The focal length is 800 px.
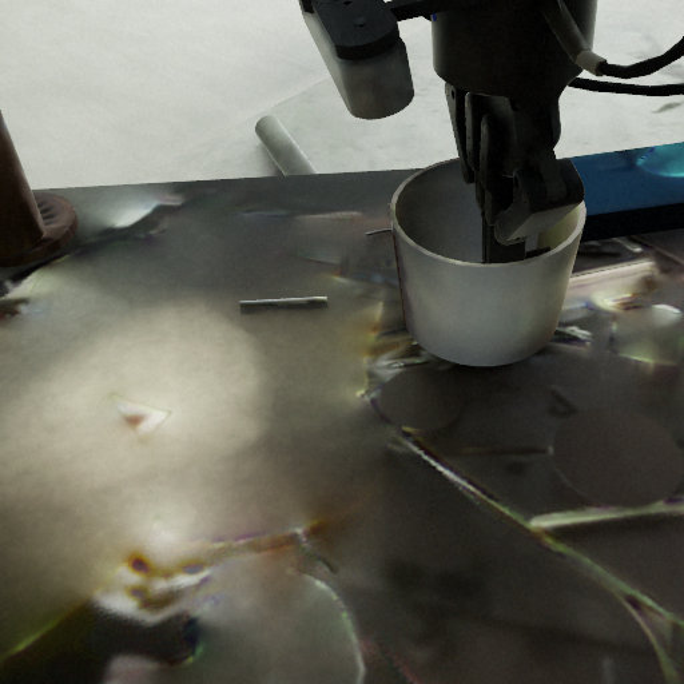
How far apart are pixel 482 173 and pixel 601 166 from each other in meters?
0.197

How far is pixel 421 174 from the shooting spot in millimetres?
480

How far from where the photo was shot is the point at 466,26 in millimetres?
345

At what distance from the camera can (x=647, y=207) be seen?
0.534m

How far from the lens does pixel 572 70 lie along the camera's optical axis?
1.175ft

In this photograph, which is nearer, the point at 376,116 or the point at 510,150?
the point at 376,116

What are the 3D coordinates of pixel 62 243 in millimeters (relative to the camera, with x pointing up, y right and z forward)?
(72, -206, 587)

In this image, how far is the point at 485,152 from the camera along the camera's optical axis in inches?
15.82

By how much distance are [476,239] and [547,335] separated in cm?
8.8

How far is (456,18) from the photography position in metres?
0.347

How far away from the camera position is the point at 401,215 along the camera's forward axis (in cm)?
47.5

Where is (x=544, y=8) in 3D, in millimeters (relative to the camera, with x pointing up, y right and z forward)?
(135, 82, 324)

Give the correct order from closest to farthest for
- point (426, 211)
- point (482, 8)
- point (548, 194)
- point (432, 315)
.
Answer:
point (482, 8) < point (548, 194) < point (432, 315) < point (426, 211)

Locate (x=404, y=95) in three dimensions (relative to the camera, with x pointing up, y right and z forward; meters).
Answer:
(0.099, 0.025, 0.321)

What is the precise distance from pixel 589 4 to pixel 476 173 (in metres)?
0.114

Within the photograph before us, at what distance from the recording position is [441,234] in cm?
51.6

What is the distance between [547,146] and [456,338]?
0.418 ft

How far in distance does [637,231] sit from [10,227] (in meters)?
0.433

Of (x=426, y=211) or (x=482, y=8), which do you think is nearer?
(x=482, y=8)

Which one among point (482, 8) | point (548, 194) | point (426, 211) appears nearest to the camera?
point (482, 8)

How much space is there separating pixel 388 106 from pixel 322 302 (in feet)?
0.707

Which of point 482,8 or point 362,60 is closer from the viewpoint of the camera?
point 362,60

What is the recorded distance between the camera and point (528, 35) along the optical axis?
0.339 m
